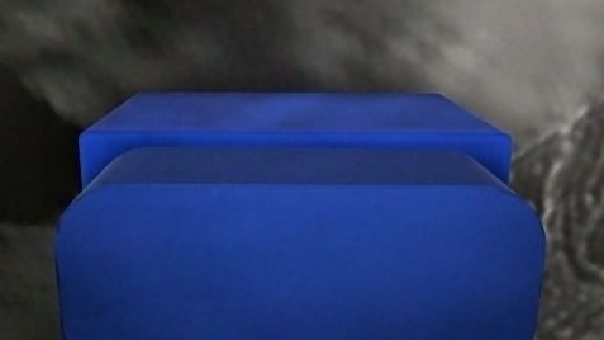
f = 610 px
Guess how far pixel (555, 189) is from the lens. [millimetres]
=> Somewhere near 132 millimetres.
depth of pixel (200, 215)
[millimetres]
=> Roughly 70 millimetres from the viewpoint.
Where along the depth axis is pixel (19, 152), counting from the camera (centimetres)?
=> The depth is 12.4 centimetres.
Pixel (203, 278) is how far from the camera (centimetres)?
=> The camera is 7.2 centimetres from pixel (203, 278).
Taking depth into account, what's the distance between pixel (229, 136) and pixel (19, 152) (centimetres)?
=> Straight line: 6.2 centimetres.
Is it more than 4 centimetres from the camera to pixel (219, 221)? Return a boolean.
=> true
